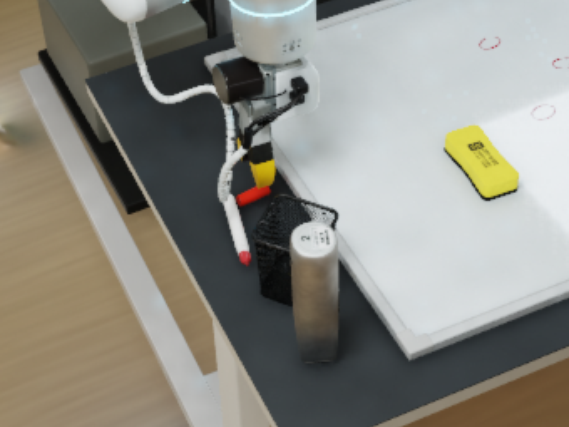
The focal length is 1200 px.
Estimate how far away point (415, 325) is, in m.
1.397
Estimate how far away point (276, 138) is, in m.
1.662
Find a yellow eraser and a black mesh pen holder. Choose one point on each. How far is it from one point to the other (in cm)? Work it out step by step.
Yellow eraser: pixel (461, 146), depth ~ 157.7 cm
Black mesh pen holder: pixel (273, 288), depth ~ 144.1 cm
Offset across the image ~ 30.5 cm
Depth offset = 157.7 - 144.1 = 13.6 cm
Total distance = sqrt(offset across the image**2 + depth offset**2) = sqrt(30.5**2 + 13.6**2) = 33.4 cm
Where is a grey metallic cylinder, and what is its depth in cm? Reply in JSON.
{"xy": [313, 258], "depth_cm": 123.8}
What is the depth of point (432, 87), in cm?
171.0
